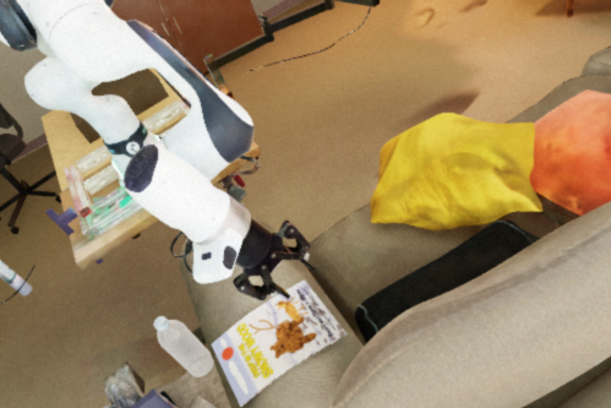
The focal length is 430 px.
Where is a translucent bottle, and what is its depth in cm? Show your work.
Position in the image: (180, 340)
Edge pixels: (175, 360), (196, 338)
Size in the image = √((196 − 175)² + (360 − 338)²) = 30 px
True size ≈ 6.3 cm
Depth = focal length × true size / size in the image = 430 × 6.3 / 30 = 90.3 cm
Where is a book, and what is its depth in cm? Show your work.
Position in the image: (239, 353)
Edge pixels: (225, 373), (324, 306)
Size in the image = √((324 − 225)² + (373 − 306)²) = 120 px
True size ≈ 22.5 cm
Depth = focal length × true size / size in the image = 430 × 22.5 / 120 = 80.6 cm
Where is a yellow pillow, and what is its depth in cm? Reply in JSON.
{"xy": [465, 170], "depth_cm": 109.0}
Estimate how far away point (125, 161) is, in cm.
121.1
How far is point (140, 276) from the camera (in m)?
2.320
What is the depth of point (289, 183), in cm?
241.8
